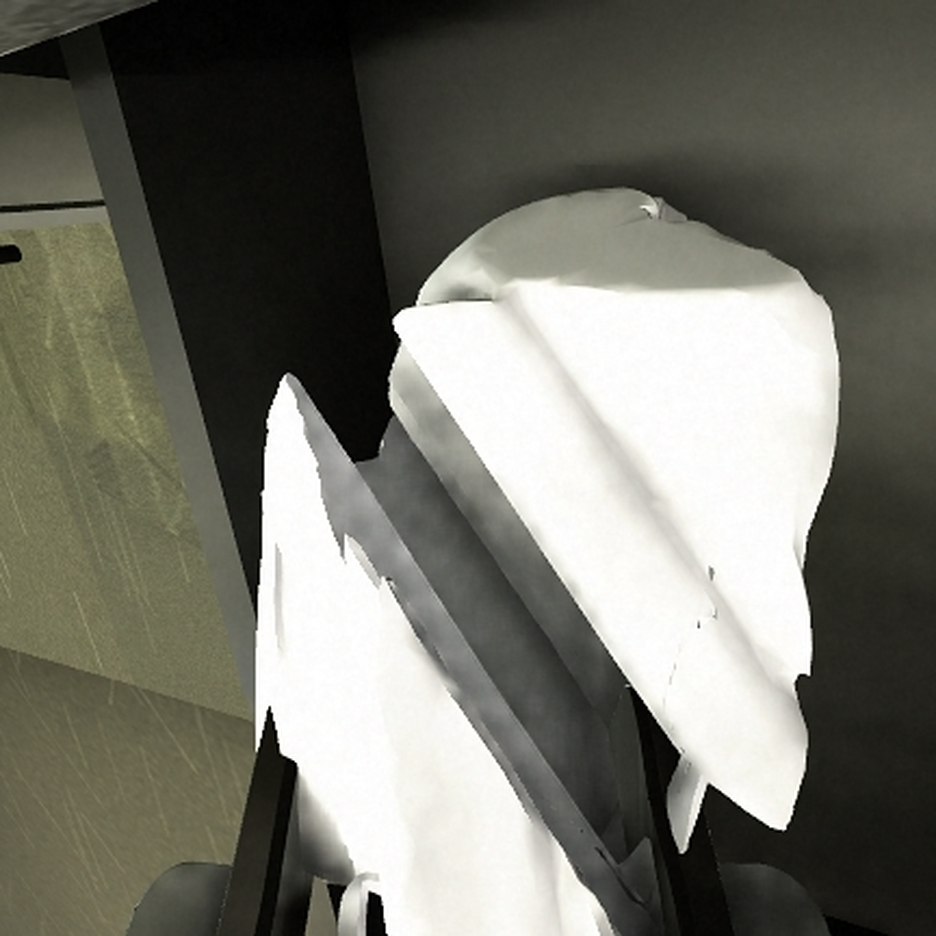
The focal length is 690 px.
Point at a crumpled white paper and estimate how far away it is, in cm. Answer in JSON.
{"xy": [544, 443], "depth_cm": 9.2}
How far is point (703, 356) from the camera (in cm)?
9.1
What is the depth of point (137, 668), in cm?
180.6
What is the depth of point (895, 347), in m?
0.16
